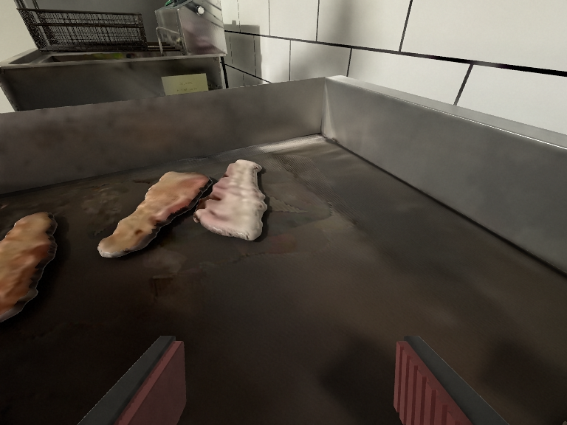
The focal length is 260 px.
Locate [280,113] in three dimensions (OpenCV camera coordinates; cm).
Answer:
(-0.5, -13.5, 35.8)

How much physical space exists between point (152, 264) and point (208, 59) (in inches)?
23.65

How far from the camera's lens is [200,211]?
0.737 feet

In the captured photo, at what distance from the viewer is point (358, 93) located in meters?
0.313

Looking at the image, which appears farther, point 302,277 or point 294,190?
point 294,190

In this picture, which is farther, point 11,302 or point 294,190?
point 294,190

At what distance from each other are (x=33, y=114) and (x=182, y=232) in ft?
0.610

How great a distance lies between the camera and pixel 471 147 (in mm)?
217

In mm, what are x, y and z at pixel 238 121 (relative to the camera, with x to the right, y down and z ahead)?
(-58, -118, 337)

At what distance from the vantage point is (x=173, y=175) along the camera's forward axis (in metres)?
0.278

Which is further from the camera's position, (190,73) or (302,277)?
(190,73)

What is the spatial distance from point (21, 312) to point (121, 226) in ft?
0.253

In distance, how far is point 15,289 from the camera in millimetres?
161

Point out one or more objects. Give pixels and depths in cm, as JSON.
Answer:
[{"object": "metal griddle surround", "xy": [433, 153], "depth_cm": 24.9}, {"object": "wire fry basket", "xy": [49, 47], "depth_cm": 56.8}, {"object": "bacon strip", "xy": [232, 214], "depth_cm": 22.3}]

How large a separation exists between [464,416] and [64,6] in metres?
1.389

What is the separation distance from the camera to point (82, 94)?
548 mm

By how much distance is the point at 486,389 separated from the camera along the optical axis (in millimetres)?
126

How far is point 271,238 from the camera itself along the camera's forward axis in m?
0.211
